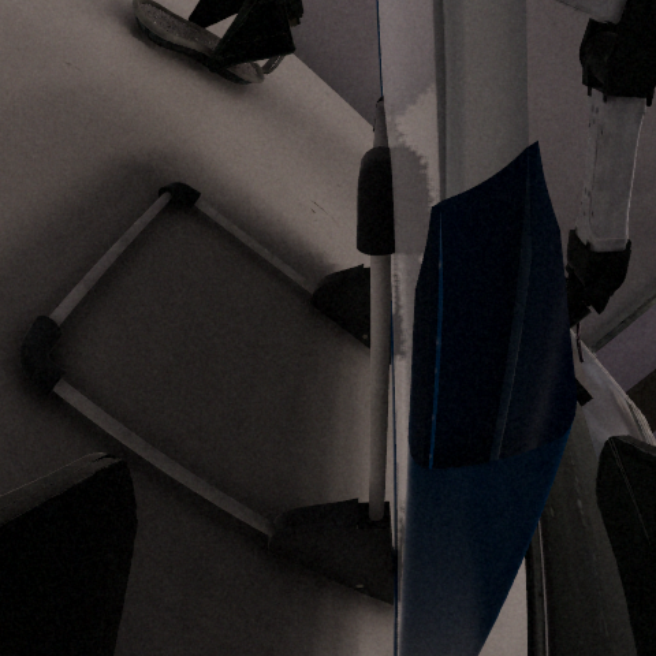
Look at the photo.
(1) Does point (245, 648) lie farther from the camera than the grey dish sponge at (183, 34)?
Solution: no
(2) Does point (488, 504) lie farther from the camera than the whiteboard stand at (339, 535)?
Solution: no
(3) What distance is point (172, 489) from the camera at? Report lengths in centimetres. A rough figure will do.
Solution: Point (172, 489) sits about 15 cm away.
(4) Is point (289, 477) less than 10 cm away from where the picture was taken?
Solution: no
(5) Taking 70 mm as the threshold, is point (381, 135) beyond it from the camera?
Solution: yes
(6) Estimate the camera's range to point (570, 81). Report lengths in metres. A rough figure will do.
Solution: Point (570, 81) sits about 0.76 m away.
